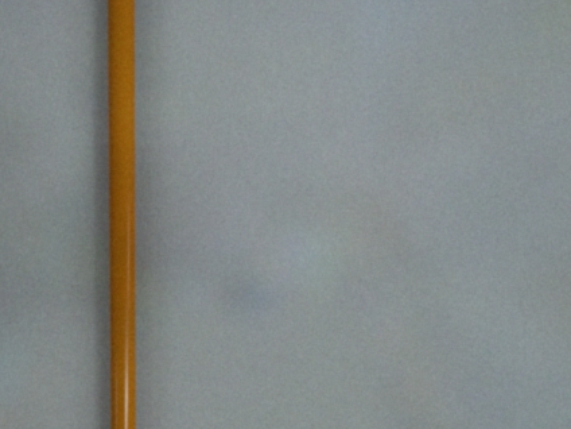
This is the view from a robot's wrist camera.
From the camera, how far is pixel 113,261?
=> approx. 6.0 inches
Estimate the real-world distance between pixel 121,408 and pixel 116,184.
=> approx. 1.4 inches
What's the depth of pixel 116,293 in this frame?
=> approx. 6.0 inches
